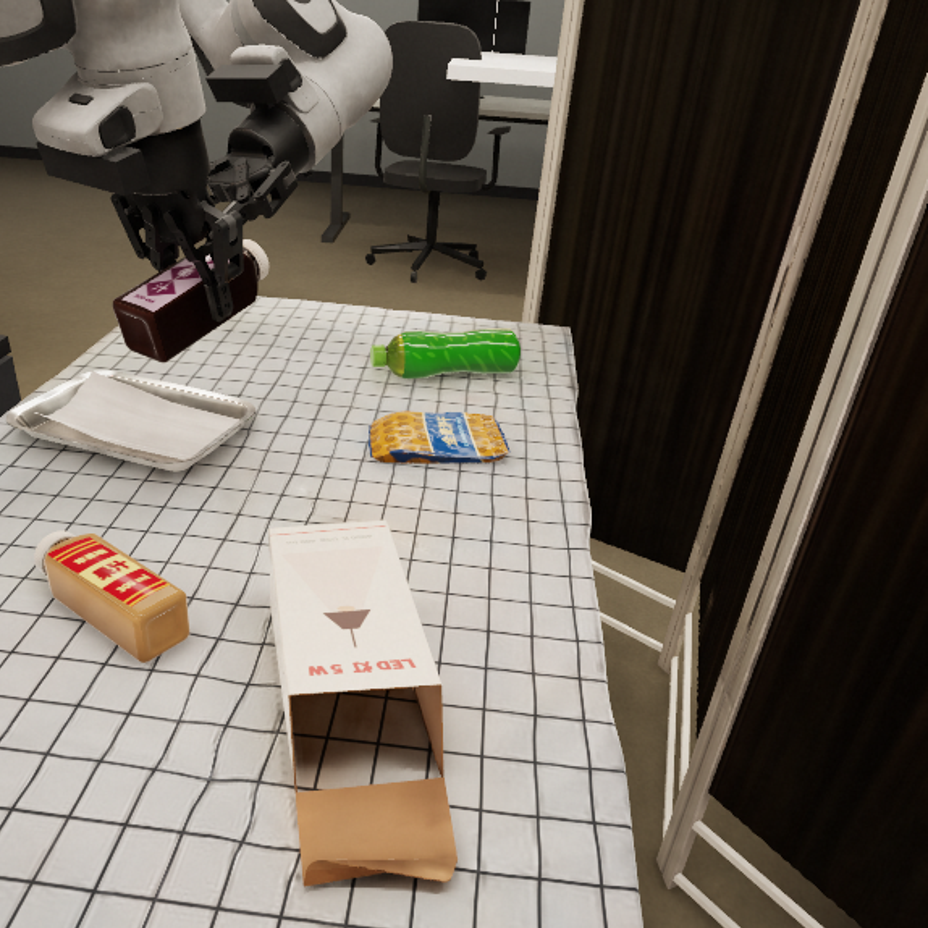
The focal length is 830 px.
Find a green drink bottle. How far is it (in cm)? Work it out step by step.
Pixel: (495, 350)
Edge pixels: (386, 354), (520, 351)
Size in pixels = sqrt((520 - 386)^2 + (354 - 351)^2) = 134 px
Physical size: about 19.3 cm
Depth = focal length * physical size / size in pixels = 830 * 19.3 / 134 = 119.5 cm
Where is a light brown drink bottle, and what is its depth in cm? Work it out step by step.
Pixel: (99, 594)
Edge pixels: (93, 627), (140, 564)
Size in pixels = sqrt((140 - 93)^2 + (627 - 564)^2) = 79 px
Physical size: about 6.5 cm
Depth = focal length * physical size / size in pixels = 830 * 6.5 / 79 = 68.3 cm
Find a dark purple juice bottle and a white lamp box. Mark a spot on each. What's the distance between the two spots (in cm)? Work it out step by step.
Dark purple juice bottle: pixel (165, 298), depth: about 71.7 cm
White lamp box: pixel (348, 621), depth: about 59.4 cm
Offset in the image plane: about 31.1 cm
Depth offset = 71.7 - 59.4 = 12.3 cm
Distance = sqrt(offset in the image plane^2 + depth offset^2) = sqrt(31.1^2 + 12.3^2) = 33.4 cm
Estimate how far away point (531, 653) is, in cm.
70.2
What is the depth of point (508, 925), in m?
0.494
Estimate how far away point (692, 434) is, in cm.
156.0
